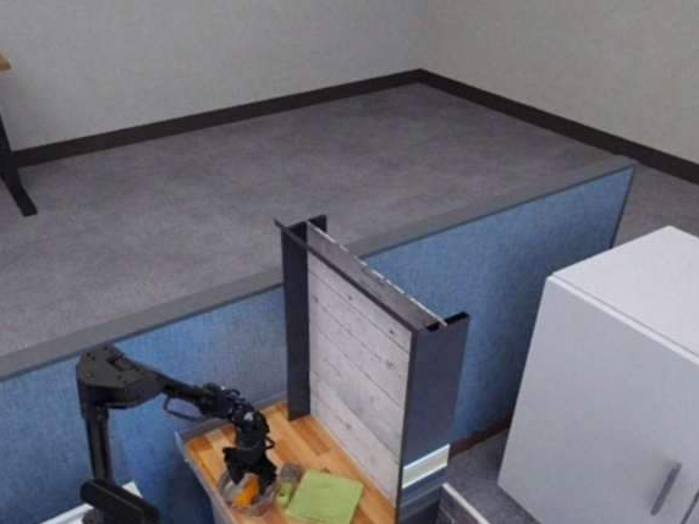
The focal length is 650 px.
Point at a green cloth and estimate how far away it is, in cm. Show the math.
Pixel: (340, 497)
Edge pixels: (295, 490), (355, 507)
Apparent size = √((355 - 295)² + (507 - 490)²) = 62 px
Actual size ≈ 10.8 cm
Depth = focal length · actual size / apparent size = 650 · 10.8 / 62 = 113.2 cm
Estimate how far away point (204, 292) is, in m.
1.204
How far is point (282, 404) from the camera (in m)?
1.309
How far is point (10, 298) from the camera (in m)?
2.680
